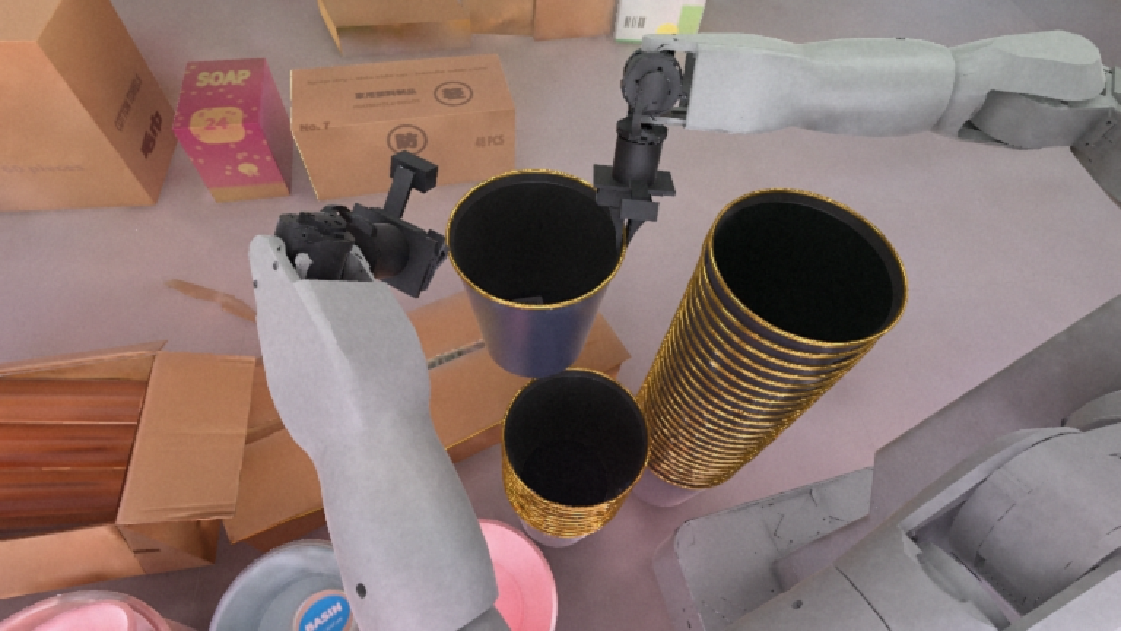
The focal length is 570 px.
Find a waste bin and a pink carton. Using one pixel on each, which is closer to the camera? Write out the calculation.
Waste bin: pixel (588, 453), depth ≈ 119.0 cm
Pink carton: pixel (238, 111), depth ≈ 156.9 cm
Depths: 119.0 < 156.9
Answer: waste bin
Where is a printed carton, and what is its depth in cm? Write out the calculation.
Position in the image: (456, 133)
Opposite edges: (293, 135), (515, 118)
Span in the image = √((515 − 293)² + (135 − 118)²) = 223 px
True span ≈ 62.4 cm
Distance = focal length × true span ÷ span in the image = 570 × 62.4 ÷ 223 = 159.5 cm
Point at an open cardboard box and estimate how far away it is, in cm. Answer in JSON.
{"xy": [210, 434], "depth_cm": 102.5}
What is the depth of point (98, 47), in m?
1.501
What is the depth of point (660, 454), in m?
1.049
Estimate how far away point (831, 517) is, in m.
1.098
